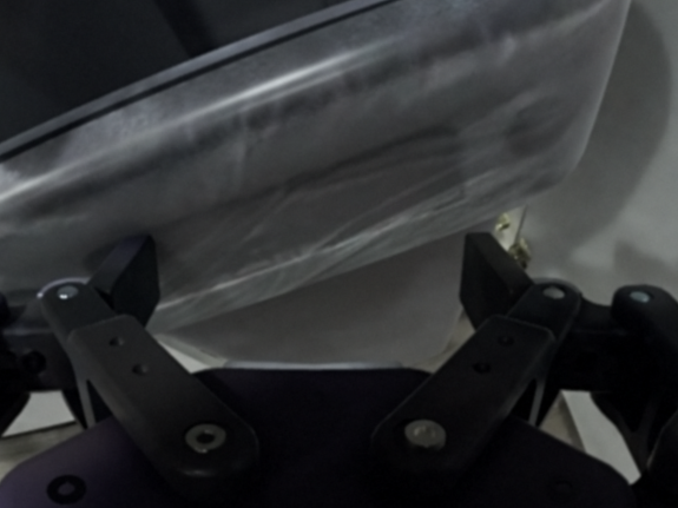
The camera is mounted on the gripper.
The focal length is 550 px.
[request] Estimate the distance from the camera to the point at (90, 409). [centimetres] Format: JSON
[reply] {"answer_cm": 8.6}
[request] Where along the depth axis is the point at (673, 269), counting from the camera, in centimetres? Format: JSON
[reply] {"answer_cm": 32.2}
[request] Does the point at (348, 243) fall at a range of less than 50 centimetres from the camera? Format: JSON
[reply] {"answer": true}
